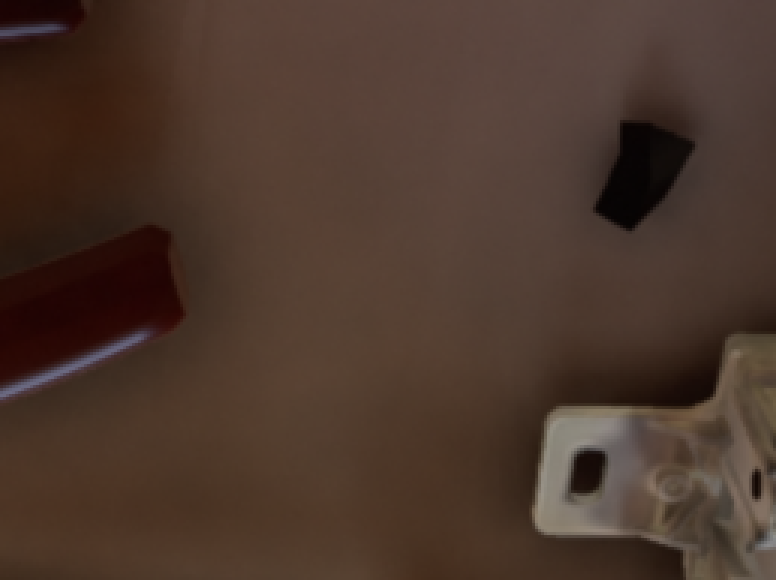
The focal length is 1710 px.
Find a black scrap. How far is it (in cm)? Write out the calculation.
Position in the image: (621, 205)
Edge pixels: (618, 224), (660, 126)
Size in pixels = √((660 - 618)² + (224 - 126)²) = 107 px
Physical size ≈ 1.3 cm
Depth = focal length × physical size / size in pixels = 1710 × 1.3 / 107 = 20.8 cm
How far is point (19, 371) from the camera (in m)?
0.198
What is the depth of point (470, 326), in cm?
22.1
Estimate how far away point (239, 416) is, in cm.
22.5
